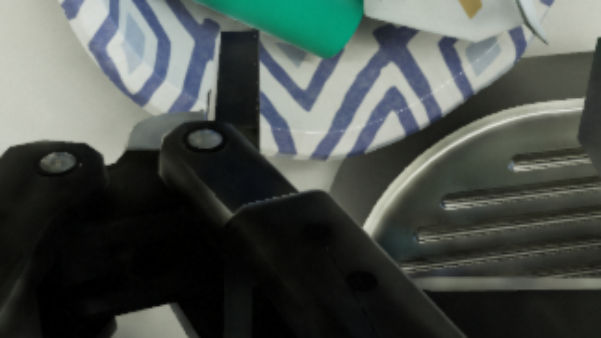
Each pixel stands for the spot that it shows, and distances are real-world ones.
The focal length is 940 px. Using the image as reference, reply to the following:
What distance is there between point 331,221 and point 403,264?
202mm

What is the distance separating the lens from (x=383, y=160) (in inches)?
11.65

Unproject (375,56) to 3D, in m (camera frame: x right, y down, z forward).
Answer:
(0.023, -0.034, 0.287)

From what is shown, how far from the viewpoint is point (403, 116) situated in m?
0.27

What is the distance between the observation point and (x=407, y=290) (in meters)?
0.09

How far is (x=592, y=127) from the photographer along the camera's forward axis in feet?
0.55

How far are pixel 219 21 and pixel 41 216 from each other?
7.42 inches

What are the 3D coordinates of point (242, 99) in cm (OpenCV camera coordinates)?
(-0.9, -1.0, 13.8)

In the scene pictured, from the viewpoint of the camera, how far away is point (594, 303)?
102 mm

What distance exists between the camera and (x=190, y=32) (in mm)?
275

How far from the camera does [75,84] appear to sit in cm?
29.0

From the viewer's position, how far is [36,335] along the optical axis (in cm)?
10.4

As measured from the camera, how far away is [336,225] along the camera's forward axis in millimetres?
98

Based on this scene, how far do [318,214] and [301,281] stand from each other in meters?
0.01

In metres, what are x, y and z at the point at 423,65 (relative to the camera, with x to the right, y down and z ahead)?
(0.036, -0.030, 0.278)
